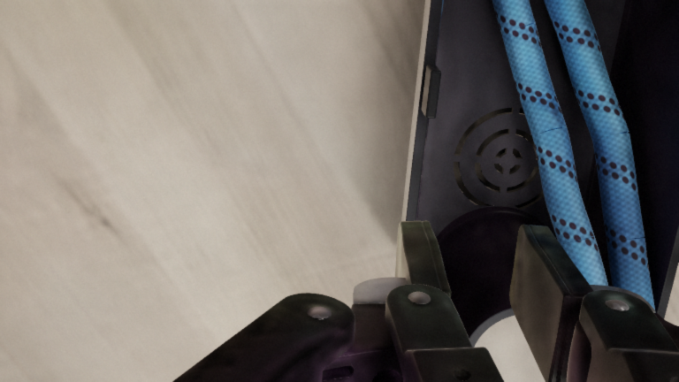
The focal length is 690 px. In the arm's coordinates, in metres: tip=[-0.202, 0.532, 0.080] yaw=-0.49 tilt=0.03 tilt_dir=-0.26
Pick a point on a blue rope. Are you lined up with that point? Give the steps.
Blue rope: at (617, 153)
Spot straight below the gripper: (420, 150)
Offset right in the picture ≈ 0.068 m
Offset up in the picture ≈ 0.007 m
Picture right, in the arm's axes = (cos(yaw), sin(yaw)) = (cos(-0.49), sin(-0.49)) = (0.882, -0.471)
Picture up, in the arm's axes = (-sin(yaw), cos(yaw)) = (0.471, 0.882)
Move = offset right * picture right + offset up * picture up = 0.068 * (0.882, -0.471) + 0.007 * (0.471, 0.882) = (0.063, -0.026) m
Goal = tip + move = (-0.202, 0.532) + (0.063, -0.026) = (-0.139, 0.506) m
Distance to move = sqrt(0.063^2 + (-0.026)^2) = 0.068 m
Lined up (within 0.02 m)? 0.068 >= 0.02, so no
